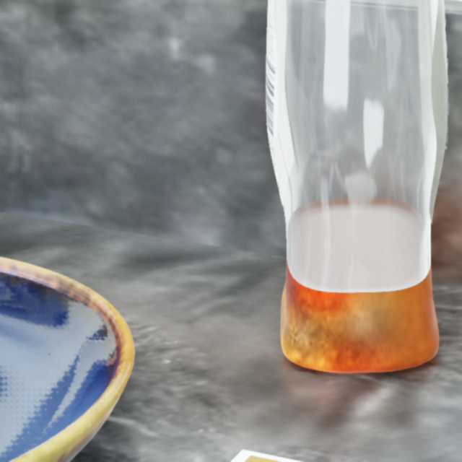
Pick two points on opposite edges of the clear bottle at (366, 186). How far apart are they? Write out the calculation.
Physical size ≈ 5.0 cm
Endpoints: (278, 186), (438, 186)
Apparent size = 438 - 278 = 160 px
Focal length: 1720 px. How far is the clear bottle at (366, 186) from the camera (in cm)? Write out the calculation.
Depth = focal length × physical size / apparent size = 1720 × 5.0 / 160 = 53.8 cm
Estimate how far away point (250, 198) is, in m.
0.644
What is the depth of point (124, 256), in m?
0.652
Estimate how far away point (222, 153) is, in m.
0.643
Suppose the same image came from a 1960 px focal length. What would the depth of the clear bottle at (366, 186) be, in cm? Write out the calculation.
Depth = focal length × physical size / apparent size = 1960 × 5.0 / 160 = 61.2 cm
